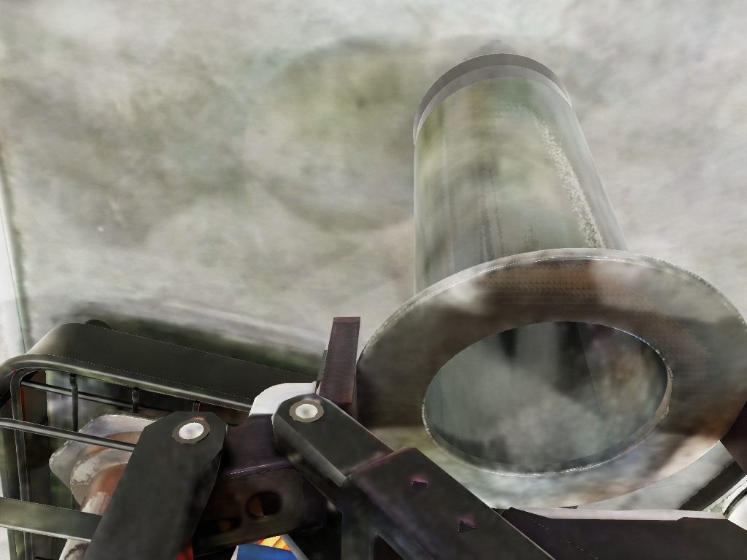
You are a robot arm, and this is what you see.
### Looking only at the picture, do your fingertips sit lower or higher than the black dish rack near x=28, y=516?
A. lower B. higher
B

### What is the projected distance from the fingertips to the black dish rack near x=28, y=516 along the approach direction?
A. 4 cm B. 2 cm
B

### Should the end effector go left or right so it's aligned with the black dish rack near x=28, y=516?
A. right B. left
B

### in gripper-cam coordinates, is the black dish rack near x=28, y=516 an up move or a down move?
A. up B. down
B

